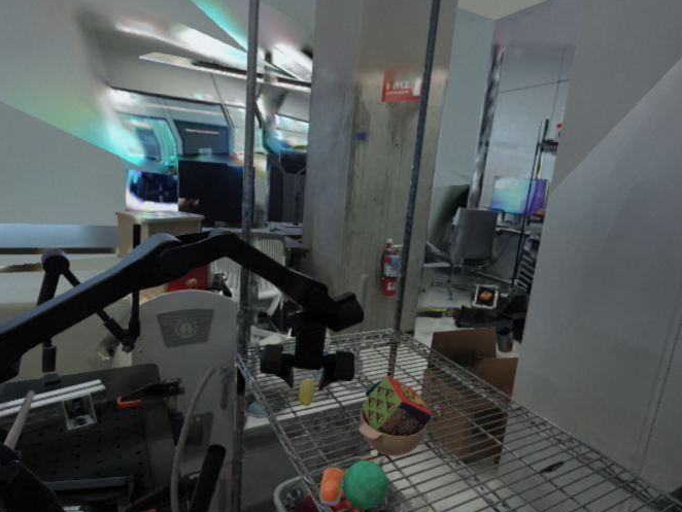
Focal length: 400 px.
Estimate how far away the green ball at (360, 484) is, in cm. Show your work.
Actual size ≈ 6.4 cm
Edge pixels: (343, 484), (387, 484)
Size in the image = 387 - 343 = 44 px
Depth = focal length · actual size / size in the image = 400 · 6.4 / 44 = 58.2 cm
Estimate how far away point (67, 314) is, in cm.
52.0
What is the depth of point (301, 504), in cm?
106.1
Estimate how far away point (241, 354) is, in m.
1.06
